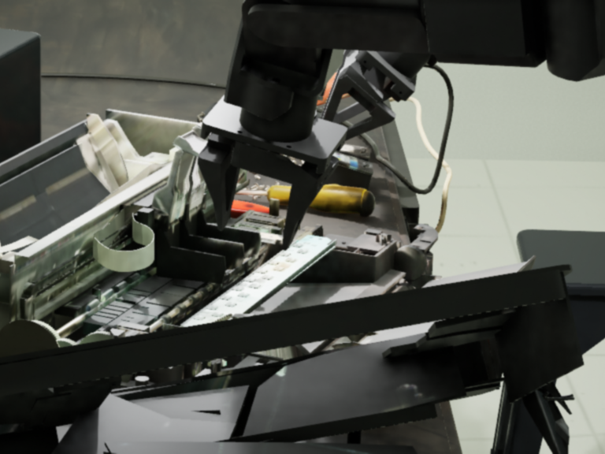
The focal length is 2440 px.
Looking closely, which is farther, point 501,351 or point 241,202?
point 241,202

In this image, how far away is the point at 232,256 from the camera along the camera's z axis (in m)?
2.078

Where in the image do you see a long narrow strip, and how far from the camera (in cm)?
[301,251], 211.9 cm

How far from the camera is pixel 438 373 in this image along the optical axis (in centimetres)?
173.8

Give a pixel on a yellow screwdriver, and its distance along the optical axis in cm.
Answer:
(330, 201), 235.9 cm

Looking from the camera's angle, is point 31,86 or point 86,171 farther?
point 31,86

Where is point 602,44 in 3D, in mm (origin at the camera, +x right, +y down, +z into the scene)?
(200, -121, 1630)

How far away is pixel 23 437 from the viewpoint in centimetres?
174.3

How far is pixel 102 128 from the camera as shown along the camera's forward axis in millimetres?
2191

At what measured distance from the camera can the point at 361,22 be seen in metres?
1.742

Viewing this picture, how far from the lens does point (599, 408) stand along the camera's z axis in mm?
3812

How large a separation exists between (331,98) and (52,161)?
319mm

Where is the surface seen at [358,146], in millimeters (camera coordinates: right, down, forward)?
(57, -82, 2488)

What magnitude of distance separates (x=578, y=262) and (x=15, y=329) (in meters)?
1.323

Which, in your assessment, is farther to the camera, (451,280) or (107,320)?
(451,280)

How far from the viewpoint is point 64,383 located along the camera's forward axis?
1.515m

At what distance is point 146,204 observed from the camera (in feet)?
6.755

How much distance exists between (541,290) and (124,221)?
569mm

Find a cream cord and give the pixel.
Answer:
[444, 165]

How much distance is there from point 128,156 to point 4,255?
0.294 meters
